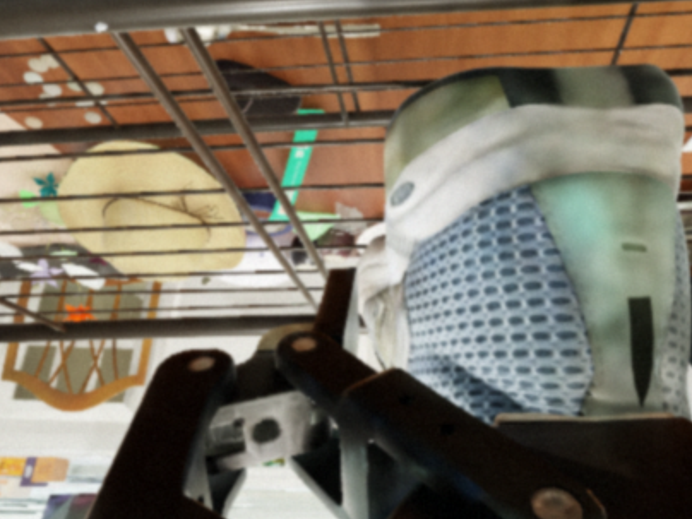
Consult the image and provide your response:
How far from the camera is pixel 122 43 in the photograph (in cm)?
15.0

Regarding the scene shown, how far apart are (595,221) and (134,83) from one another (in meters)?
0.643

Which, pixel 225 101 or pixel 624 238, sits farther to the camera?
pixel 225 101

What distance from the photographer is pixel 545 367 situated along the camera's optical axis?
11.8cm

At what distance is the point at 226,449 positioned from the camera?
0.113m

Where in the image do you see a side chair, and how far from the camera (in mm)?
(136, 379), 1954 mm

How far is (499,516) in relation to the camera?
7.0 centimetres

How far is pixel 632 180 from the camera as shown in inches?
4.77

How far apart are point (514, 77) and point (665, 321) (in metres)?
0.062

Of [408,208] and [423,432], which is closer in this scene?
[423,432]

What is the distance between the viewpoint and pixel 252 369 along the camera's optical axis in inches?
4.63

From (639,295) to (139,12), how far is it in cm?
12.6

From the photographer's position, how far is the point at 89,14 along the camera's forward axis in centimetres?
13.7

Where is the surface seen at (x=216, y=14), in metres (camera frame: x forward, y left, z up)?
(0.133, 0.029, 0.057)

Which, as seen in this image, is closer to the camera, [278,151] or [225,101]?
[225,101]

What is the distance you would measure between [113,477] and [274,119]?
1.355ft

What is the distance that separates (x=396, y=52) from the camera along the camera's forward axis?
585mm

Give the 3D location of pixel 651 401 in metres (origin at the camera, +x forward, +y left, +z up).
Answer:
(0.114, -0.062, -0.028)
